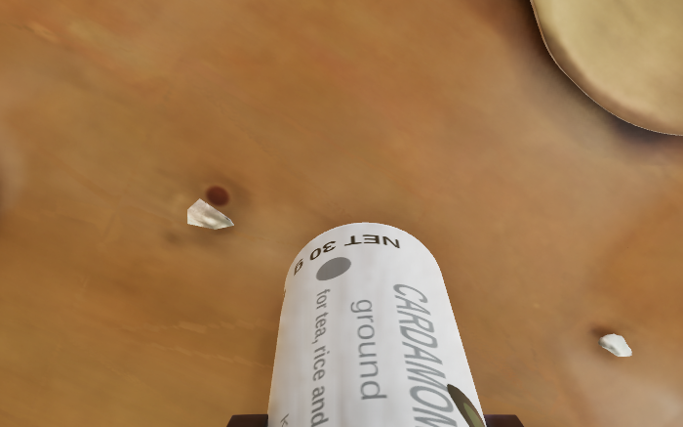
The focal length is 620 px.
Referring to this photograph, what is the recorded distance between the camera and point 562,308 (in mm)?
195

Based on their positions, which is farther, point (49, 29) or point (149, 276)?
point (149, 276)

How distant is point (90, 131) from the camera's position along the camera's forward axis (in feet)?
0.574

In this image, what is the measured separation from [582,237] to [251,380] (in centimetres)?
11.8

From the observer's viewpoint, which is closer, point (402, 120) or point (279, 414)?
point (279, 414)

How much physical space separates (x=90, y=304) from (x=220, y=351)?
0.045m

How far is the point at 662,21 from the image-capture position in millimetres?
151

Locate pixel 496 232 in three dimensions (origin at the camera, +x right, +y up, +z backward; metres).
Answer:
(0.046, -0.006, -0.185)

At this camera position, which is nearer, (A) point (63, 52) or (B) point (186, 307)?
(A) point (63, 52)

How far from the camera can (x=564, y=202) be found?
0.591 ft

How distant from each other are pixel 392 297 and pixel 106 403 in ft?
0.478

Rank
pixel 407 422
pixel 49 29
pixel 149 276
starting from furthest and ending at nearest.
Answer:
pixel 149 276 → pixel 49 29 → pixel 407 422

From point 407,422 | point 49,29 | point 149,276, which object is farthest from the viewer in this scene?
point 149,276

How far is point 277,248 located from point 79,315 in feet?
0.232

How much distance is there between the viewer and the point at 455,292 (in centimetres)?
19.4

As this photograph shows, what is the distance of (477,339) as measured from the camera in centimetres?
20.1

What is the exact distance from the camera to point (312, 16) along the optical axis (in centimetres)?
16.0

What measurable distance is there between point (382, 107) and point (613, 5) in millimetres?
61

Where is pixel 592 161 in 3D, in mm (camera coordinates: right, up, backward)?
(71, 15, -174)

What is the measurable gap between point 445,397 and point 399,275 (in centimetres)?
3.4

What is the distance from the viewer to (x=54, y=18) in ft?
0.532

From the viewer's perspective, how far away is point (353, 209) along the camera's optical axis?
18.3 cm

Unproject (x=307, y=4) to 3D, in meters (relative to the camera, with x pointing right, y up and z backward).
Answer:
(-0.009, 0.053, -0.159)
